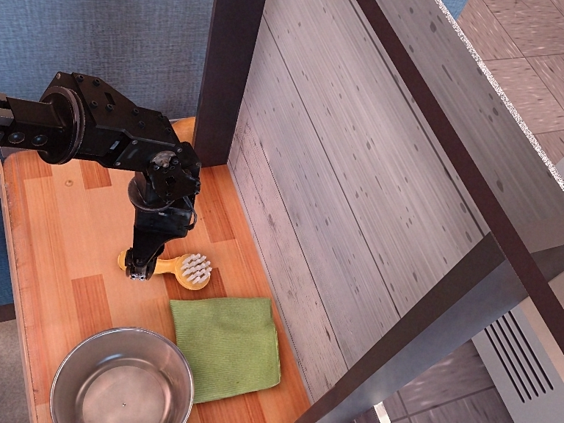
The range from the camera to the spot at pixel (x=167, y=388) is five hundred thirty-one millimetres.
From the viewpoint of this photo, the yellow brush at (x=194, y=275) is five hundred seventy-one millimetres away.
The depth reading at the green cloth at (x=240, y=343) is five hundred sixty-six millimetres.
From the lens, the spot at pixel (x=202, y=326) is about five hundred sixty-six millimetres away.
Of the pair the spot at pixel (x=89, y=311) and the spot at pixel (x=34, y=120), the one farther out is the spot at pixel (x=89, y=311).
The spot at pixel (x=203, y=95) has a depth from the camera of five hundred sixty-six millimetres.
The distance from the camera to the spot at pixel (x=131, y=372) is five hundred thirty-two millimetres.
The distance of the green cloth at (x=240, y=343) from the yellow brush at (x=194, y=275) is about eighty-three millimetres.
